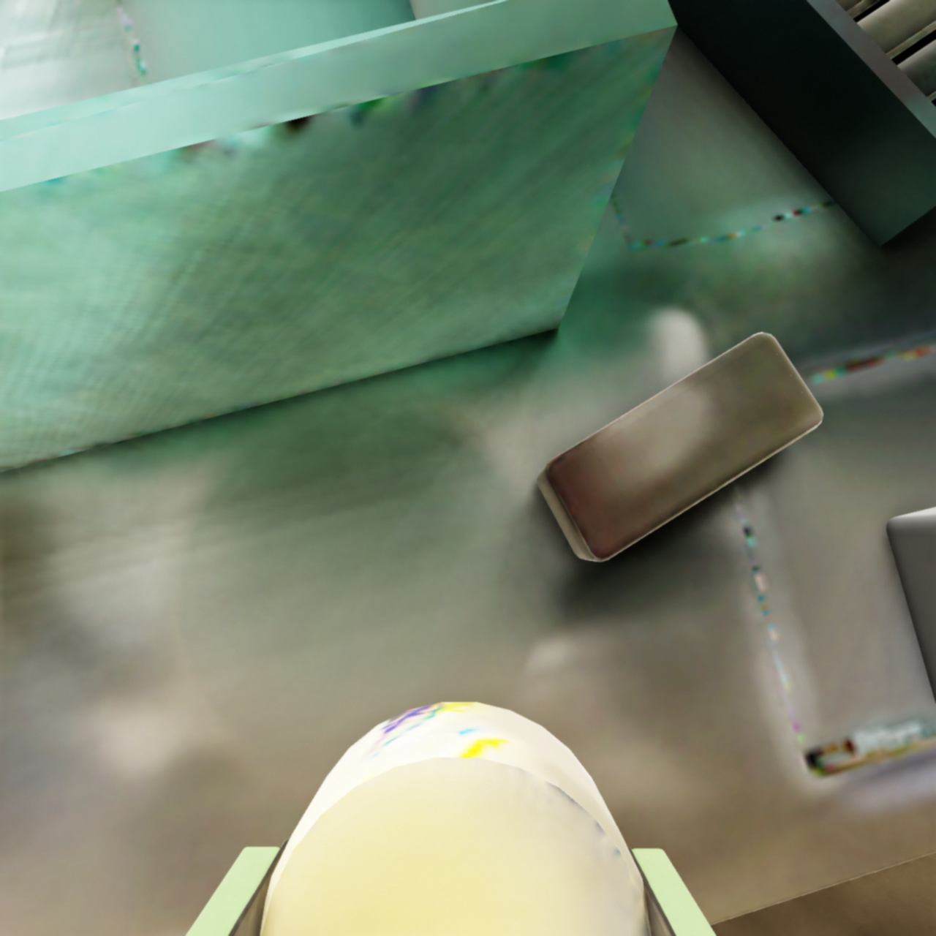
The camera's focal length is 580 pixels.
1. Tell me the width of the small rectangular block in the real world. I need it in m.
Approx. 0.033 metres.
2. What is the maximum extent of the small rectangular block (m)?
Approx. 0.084 metres.
